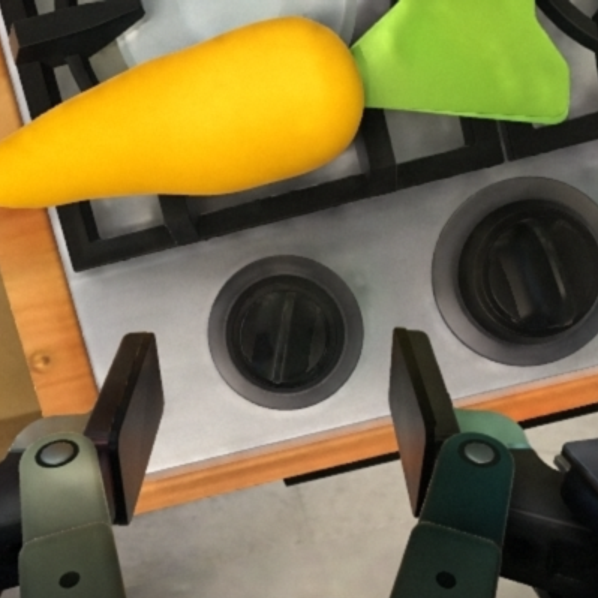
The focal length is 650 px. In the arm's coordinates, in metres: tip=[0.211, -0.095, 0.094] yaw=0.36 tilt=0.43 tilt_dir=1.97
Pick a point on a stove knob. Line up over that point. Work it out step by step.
Stove knob: at (290, 310)
Going straight down, the gripper lands at: (282, 343)
Offset right in the image ≈ 0.001 m
Offset up in the image ≈ 0.009 m
Image right, in the arm's axes = (cos(yaw), sin(yaw)) = (cos(0.36), sin(0.36)) = (0.936, 0.352)
Image up, in the arm's axes = (-sin(yaw), cos(yaw)) = (-0.352, 0.936)
Move = offset right × image right + offset up × image up = 0.001 × (0.936, 0.352) + 0.009 × (-0.352, 0.936) = (-0.002, 0.009) m
Goal = tip + move = (0.211, -0.095) + (-0.002, 0.009) = (0.209, -0.086) m
Distance to move = √((-0.002)² + 0.009²) = 0.009 m
Lined up already (within 0.02 m)? 0.009 < 0.02, so yes
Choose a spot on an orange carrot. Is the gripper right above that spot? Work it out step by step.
Orange carrot: at (249, 135)
Going straight down, the gripper lands at: (282, 343)
Offset right in the image ≈ -0.008 m
Offset up in the image ≈ 0.055 m
Image right, in the arm's axes = (cos(yaw), sin(yaw)) = (cos(0.36), sin(0.36)) = (0.936, 0.352)
Image up, in the arm's axes = (-sin(yaw), cos(yaw)) = (-0.352, 0.936)
Move = offset right × image right + offset up × image up = -0.008 × (0.936, 0.352) + 0.055 × (-0.352, 0.936) = (-0.027, 0.049) m
Goal = tip + move = (0.211, -0.095) + (-0.027, 0.049) = (0.184, -0.046) m
Distance to move = √((-0.027)² + 0.049²) = 0.056 m
Lined up (within 0.02 m)? 0.056 ≥ 0.02, so no
